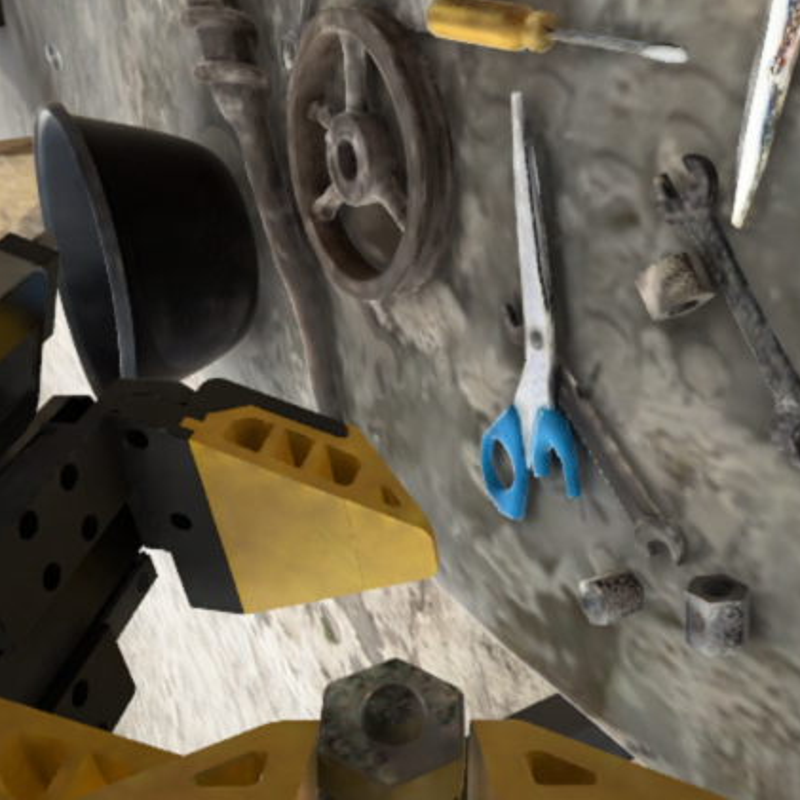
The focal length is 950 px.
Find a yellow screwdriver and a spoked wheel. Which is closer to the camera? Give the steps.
Yellow screwdriver: pixel (525, 33), depth ≈ 34.5 cm
Spoked wheel: pixel (426, 145), depth ≈ 43.3 cm
Depths: 34.5 < 43.3
Closer: yellow screwdriver
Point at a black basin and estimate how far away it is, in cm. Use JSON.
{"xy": [149, 312], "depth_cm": 61.5}
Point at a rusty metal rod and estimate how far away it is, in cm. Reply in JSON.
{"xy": [246, 109], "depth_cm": 58.1}
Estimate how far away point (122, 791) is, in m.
0.075
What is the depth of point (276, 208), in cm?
59.1
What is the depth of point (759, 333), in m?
0.296
